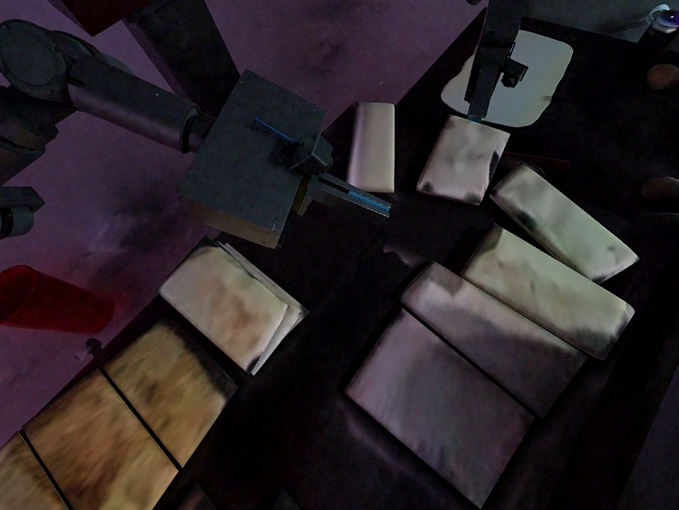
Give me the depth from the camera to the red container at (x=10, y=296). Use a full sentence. Looking through the camera, the red container at (x=10, y=296) is about 1379 millimetres away.
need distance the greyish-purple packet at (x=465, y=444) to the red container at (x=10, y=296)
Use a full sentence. The segment joining the greyish-purple packet at (x=465, y=444) and the red container at (x=10, y=296) has a length of 2033 millimetres.
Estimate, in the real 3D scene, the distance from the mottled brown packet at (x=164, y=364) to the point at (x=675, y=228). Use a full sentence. The distance from the mottled brown packet at (x=164, y=364) to the point at (x=675, y=228) is 762 millimetres.
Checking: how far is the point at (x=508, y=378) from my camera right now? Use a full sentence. From the lens, the point at (x=508, y=378) is about 291 millimetres away.
